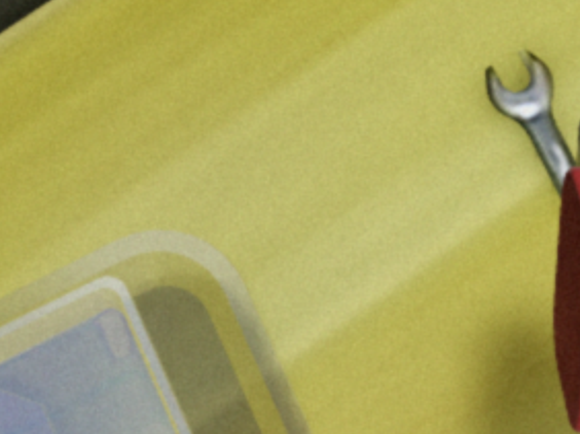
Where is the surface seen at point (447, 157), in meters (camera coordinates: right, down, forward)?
(0.048, -0.018, 0.405)

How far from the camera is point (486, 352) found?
0.398 m

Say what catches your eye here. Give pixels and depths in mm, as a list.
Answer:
- small silver open-end wrench (523, 105): 402 mm

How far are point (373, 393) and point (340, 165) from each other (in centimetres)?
7.0

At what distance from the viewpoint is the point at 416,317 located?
15.69 inches

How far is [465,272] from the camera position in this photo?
401 millimetres

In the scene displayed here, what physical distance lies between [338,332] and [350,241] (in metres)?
0.028

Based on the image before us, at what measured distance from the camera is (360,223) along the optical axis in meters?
0.401

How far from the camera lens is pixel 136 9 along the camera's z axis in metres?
0.407

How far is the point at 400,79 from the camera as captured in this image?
16.03 inches

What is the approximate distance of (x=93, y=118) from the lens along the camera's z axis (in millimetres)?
402

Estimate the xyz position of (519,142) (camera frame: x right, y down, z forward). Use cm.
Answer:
(7.1, -2.3, 40.6)

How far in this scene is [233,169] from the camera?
1.318 ft

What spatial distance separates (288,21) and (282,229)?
6.6 cm
